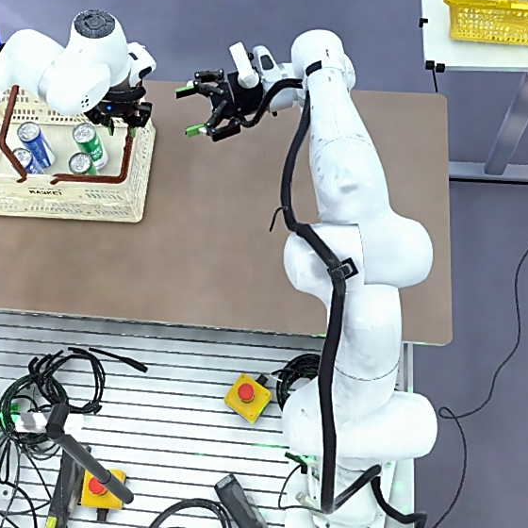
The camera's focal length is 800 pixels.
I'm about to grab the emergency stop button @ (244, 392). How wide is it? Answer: 0.08 m
